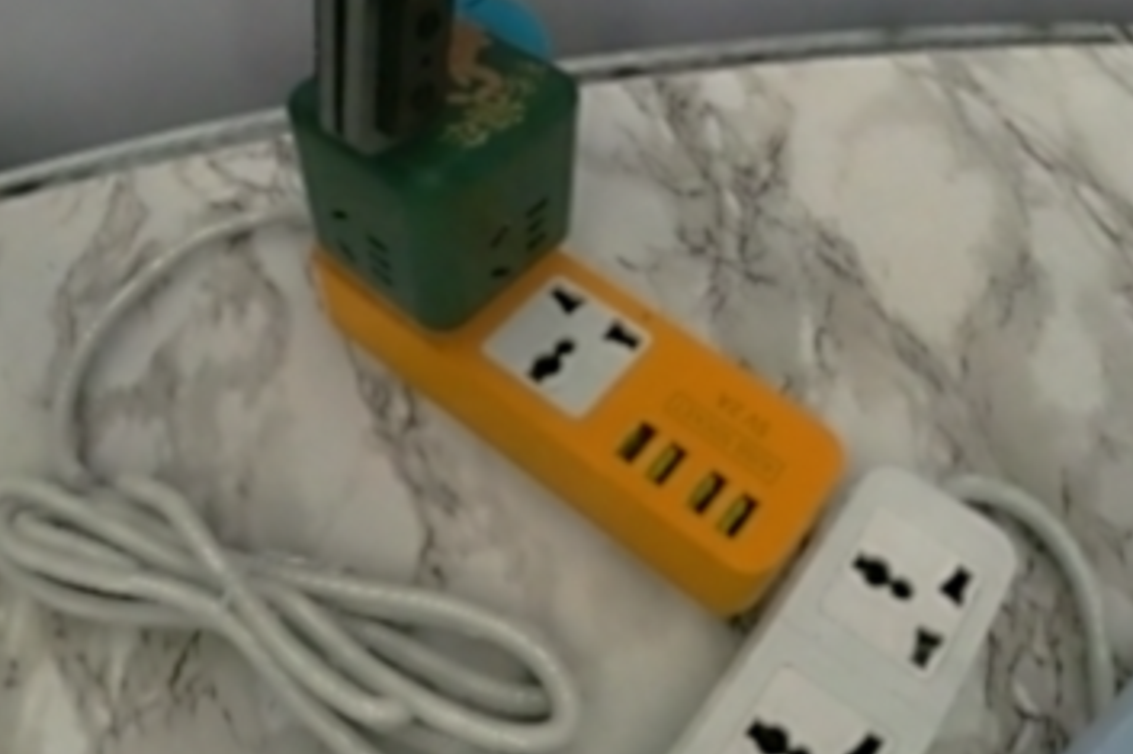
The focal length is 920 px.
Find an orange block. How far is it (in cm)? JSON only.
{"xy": [627, 409], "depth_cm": 23.2}
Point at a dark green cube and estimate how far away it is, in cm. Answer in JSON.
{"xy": [467, 171], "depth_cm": 20.0}
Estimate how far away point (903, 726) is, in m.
0.184
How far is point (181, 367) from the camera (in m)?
0.282
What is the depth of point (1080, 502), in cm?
24.2
